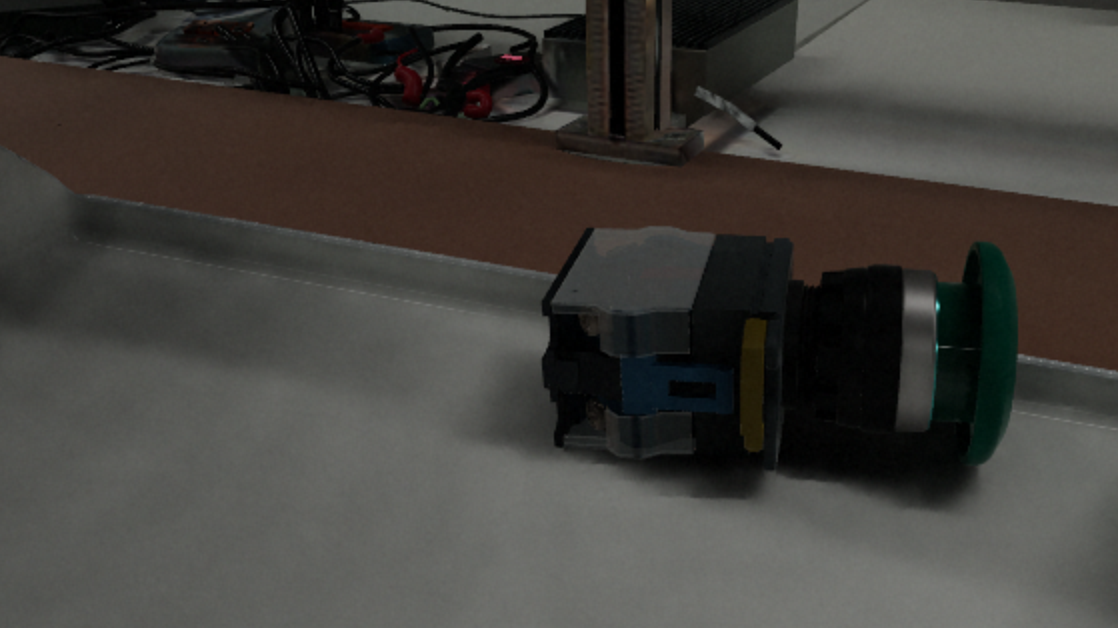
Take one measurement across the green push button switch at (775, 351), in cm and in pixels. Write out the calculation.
Physical size ≈ 7.8 cm
Opposite edges: (550, 340), (1015, 363)
Size in the image = √((1015 − 550)² + (363 − 340)²) = 466 px
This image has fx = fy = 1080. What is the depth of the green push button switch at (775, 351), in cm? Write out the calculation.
Depth = focal length × physical size / size in the image = 1080 × 7.8 / 466 = 18.1 cm
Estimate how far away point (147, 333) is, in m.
0.22
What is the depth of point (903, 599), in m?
0.16
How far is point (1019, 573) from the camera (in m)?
0.17
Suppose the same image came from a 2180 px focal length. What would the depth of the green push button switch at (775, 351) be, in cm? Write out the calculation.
Depth = focal length × physical size / size in the image = 2180 × 7.8 / 466 = 36.5 cm
